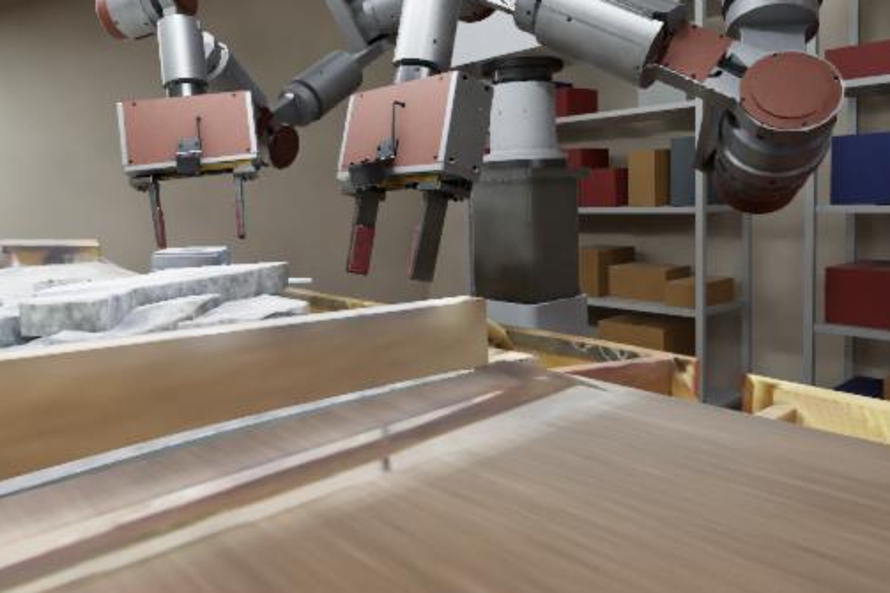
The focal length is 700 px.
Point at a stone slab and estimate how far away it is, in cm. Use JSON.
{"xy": [71, 305], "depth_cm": 46.6}
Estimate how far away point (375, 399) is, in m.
0.321
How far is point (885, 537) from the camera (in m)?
0.183
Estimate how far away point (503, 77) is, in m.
1.046
